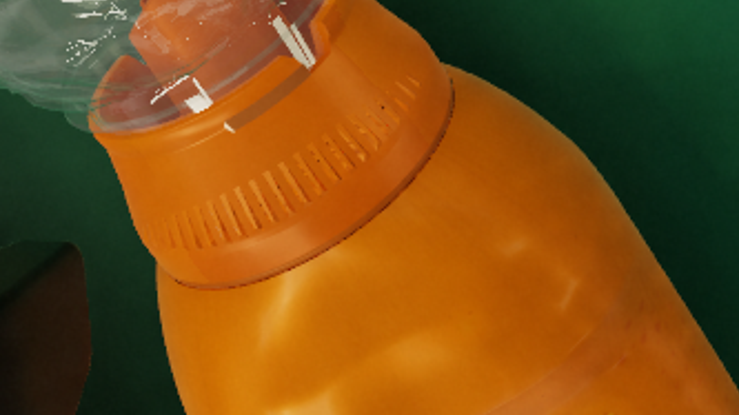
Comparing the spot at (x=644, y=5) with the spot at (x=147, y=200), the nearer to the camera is the spot at (x=147, y=200).
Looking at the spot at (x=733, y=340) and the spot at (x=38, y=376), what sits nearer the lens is the spot at (x=38, y=376).
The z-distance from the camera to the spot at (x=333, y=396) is twenty-three centimetres.
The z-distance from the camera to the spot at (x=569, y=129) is thirty centimetres.
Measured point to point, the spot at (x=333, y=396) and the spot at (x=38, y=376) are thirteen centimetres apart.
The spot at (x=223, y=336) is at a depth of twenty-four centimetres.
